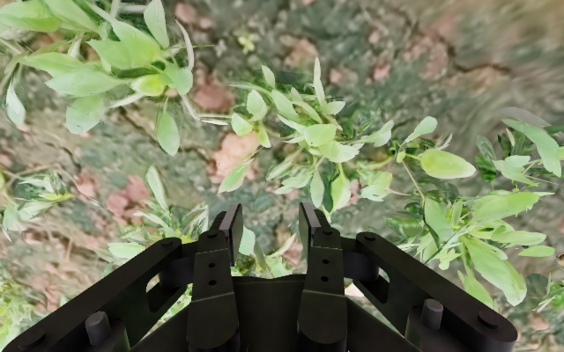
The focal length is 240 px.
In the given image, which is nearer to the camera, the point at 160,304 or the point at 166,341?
the point at 166,341

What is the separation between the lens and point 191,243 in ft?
0.378

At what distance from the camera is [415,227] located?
0.180 meters

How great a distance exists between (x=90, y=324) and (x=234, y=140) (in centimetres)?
13.1

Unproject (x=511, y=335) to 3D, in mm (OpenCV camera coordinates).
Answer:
(60, 42, 62)

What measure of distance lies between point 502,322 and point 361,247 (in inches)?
1.89

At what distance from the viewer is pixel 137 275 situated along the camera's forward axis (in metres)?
0.086

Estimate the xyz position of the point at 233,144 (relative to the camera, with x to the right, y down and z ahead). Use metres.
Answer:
(-0.036, -0.023, 0.177)

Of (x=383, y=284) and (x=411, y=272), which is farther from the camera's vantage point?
(x=383, y=284)

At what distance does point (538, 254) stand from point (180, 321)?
18.4cm

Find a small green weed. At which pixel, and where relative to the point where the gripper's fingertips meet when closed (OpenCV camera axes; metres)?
[226,185], offset (-0.028, -0.023, -0.005)

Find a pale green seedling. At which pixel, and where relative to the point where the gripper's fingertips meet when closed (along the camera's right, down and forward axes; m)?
[156, 12], offset (-0.049, -0.101, -0.047)

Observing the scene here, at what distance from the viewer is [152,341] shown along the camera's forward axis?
0.063 meters

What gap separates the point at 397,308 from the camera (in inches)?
3.52

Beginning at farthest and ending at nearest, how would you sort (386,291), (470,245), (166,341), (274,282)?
(470,245), (386,291), (274,282), (166,341)

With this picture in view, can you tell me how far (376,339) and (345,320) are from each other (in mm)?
13

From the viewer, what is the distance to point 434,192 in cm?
16.9

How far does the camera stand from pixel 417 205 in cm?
19.5

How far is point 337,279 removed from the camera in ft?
0.249
